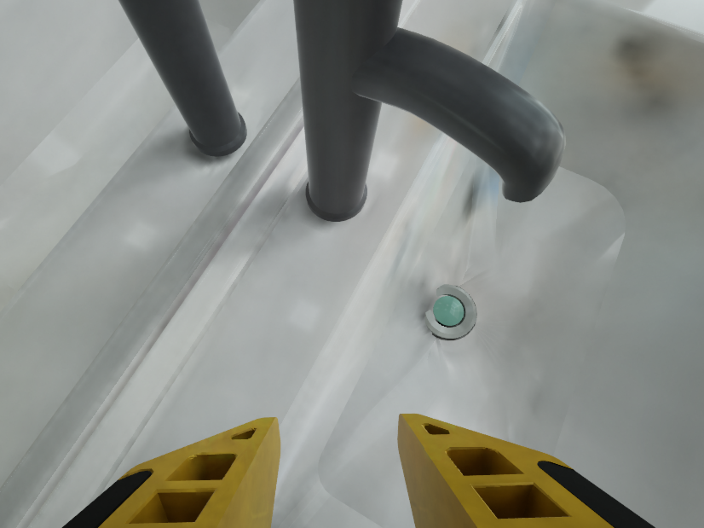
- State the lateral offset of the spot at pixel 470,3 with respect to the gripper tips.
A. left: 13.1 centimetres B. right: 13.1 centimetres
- B
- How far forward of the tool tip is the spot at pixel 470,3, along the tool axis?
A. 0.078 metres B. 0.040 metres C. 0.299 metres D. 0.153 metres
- C
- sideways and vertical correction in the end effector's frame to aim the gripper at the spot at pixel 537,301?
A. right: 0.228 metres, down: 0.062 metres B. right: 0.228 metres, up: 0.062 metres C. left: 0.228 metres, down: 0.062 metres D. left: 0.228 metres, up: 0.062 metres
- A
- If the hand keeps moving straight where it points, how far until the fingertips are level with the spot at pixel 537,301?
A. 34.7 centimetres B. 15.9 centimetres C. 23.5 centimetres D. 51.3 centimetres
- C
